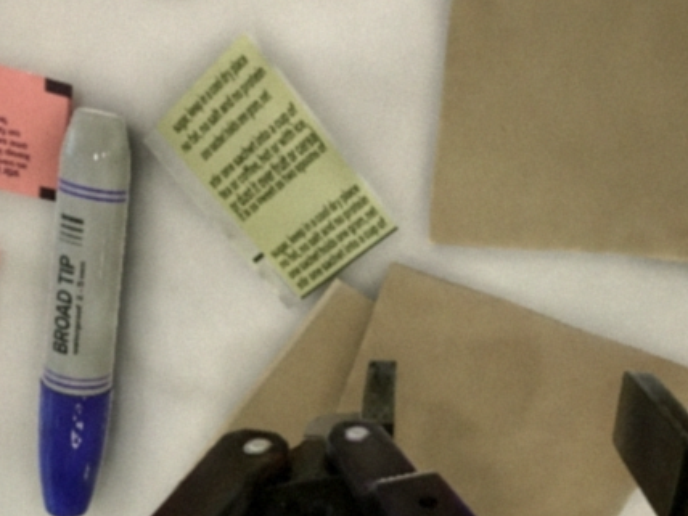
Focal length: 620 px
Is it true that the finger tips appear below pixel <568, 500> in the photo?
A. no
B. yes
A.
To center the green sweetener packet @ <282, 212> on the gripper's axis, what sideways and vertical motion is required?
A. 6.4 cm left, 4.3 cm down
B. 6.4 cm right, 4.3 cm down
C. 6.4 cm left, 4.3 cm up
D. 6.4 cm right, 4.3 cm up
C.
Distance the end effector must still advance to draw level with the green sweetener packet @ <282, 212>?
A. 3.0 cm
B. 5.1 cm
A.
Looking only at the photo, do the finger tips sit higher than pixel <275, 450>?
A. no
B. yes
B.
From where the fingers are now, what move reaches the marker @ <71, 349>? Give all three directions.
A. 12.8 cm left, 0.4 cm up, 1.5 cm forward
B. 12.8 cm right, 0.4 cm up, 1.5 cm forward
A.
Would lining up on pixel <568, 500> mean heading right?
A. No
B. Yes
B.
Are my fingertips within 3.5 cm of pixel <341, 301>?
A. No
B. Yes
A.
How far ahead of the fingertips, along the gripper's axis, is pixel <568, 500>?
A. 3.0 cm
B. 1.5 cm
A.
